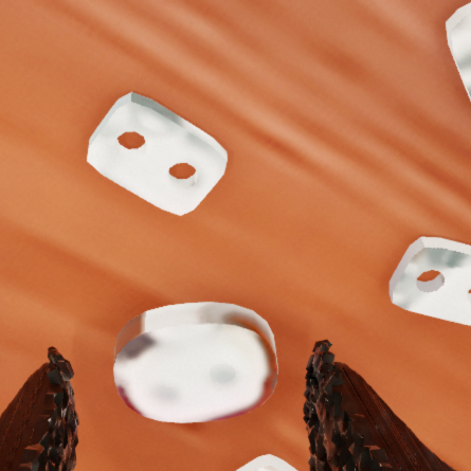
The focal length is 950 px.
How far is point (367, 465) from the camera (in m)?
0.117
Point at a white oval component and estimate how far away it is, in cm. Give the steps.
Location: (157, 357)
Endpoints: (113, 367), (277, 357)
Size in pixels = √((277 − 113)² + (367 − 357)²) = 164 px
True size ≈ 2.6 cm
Depth = focal length × true size / size in pixels = 950 × 2.6 / 164 = 15.1 cm
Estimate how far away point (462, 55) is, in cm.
12.2
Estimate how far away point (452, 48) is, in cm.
12.2
